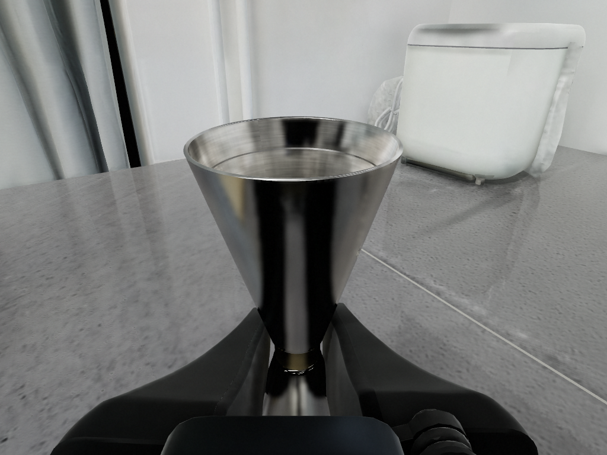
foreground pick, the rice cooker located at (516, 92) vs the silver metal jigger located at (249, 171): the silver metal jigger
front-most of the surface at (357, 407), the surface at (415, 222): the surface at (357, 407)
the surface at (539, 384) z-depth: 223 mm
